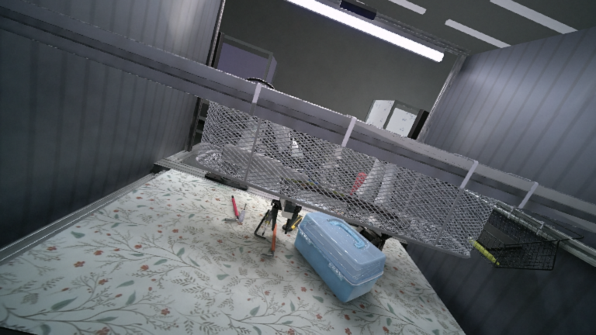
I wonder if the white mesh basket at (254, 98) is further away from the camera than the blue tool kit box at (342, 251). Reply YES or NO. NO.
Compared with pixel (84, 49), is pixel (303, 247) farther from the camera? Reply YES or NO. YES.
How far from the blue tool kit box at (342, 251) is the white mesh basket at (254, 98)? They're about 0.538 meters apart.
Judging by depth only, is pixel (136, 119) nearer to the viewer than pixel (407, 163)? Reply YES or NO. NO.
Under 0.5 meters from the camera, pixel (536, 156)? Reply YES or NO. NO.
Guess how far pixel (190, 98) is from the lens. Around 1.125 meters.
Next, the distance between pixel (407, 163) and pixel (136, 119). That's roughly 0.862 meters.
